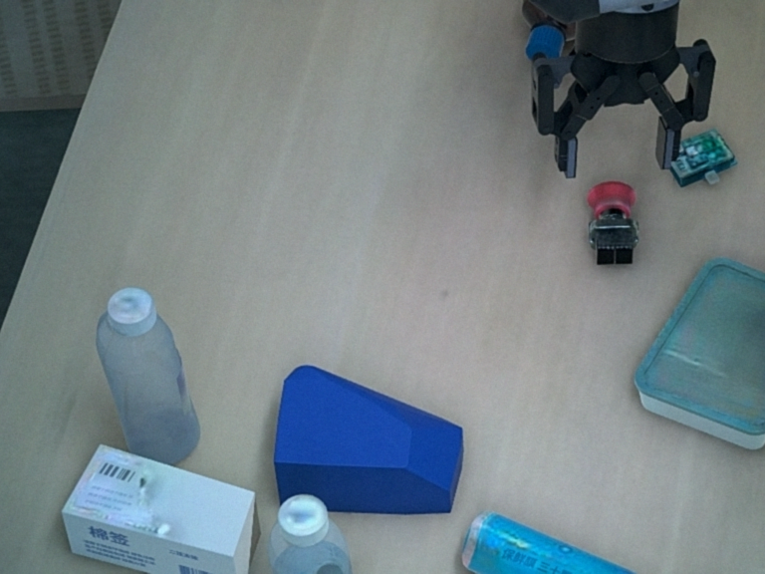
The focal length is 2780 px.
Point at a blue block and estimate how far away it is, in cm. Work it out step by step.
Location: (361, 466)
Opposite edges: (276, 433), (463, 453)
Size in pixels = √((463 - 276)² + (453 - 433)²) = 188 px
Physical size ≈ 14.0 cm
Depth = focal length · physical size / size in pixels = 2780 · 14.0 / 188 = 207.0 cm
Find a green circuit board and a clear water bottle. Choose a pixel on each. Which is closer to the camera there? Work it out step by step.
Green circuit board: pixel (712, 150), depth ≈ 226.0 cm
Clear water bottle: pixel (142, 365), depth ≈ 199.3 cm
Comparison: 199.3 < 226.0
Answer: clear water bottle
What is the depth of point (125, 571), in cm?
204.0
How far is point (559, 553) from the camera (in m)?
1.99
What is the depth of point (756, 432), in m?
2.06
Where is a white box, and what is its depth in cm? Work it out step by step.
Location: (110, 493)
Opposite edges: (71, 493), (254, 550)
Size in pixels = √((254 - 71)² + (550 - 493)²) = 192 px
Physical size ≈ 13.9 cm
Depth = focal length · physical size / size in pixels = 2780 · 13.9 / 192 = 201.3 cm
